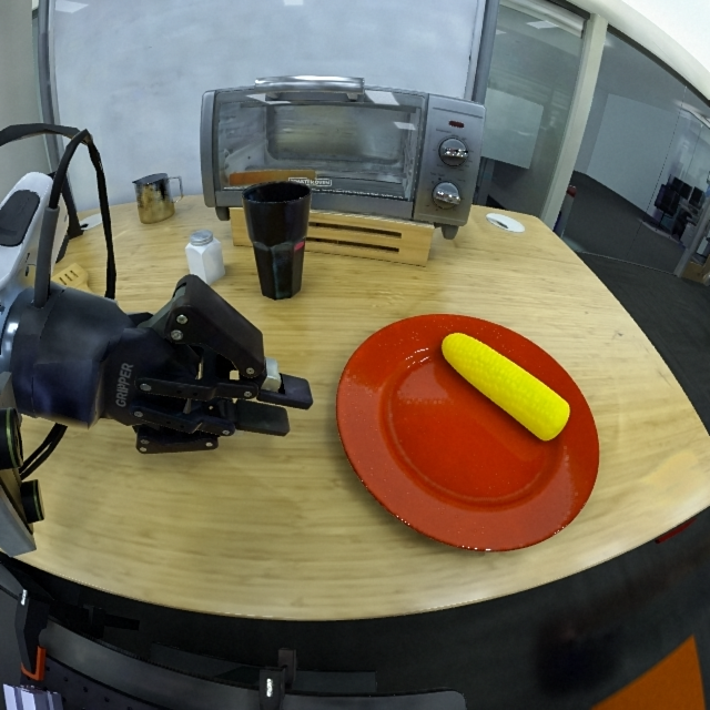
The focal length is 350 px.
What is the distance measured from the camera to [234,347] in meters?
0.160

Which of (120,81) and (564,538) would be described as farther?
(120,81)

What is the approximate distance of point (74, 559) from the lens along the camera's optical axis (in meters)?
0.177

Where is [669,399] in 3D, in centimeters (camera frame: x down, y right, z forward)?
(6.4, 44.7, 34.8)

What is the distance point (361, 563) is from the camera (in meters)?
0.216

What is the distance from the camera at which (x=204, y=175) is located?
423 millimetres

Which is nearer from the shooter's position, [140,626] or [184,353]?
[184,353]

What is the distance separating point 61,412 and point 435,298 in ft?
1.369

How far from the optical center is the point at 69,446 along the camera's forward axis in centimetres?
24.4

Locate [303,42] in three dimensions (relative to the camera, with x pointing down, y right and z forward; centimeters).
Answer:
(-64.4, -10.6, 50.7)

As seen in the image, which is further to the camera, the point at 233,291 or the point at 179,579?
the point at 233,291

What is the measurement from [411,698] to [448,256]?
581mm

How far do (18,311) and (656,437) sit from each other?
575 mm

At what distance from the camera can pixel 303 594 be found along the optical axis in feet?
0.644

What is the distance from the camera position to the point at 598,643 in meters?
0.661

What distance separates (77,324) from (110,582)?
0.645 feet

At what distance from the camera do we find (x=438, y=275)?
0.488m
